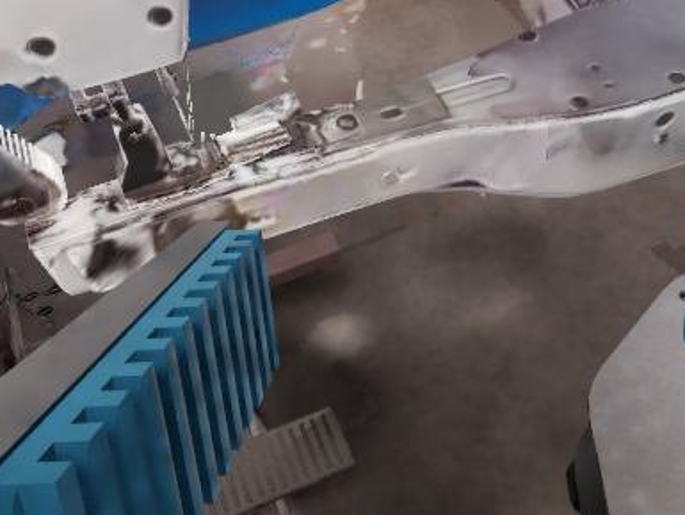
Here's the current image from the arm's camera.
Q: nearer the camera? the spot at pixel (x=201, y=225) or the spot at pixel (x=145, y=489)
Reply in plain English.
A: The closer one is the spot at pixel (x=145, y=489).
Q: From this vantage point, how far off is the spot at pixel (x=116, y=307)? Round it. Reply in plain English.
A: Estimated at 7 cm.
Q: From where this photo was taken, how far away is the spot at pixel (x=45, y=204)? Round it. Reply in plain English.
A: 31 cm.
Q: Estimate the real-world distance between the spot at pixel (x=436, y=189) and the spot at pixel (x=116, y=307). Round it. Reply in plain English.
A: I get 31 cm.
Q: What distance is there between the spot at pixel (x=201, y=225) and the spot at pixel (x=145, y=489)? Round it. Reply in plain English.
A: roughly 4 cm
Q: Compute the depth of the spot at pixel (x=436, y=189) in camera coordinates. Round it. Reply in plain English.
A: I'd say 37 cm.
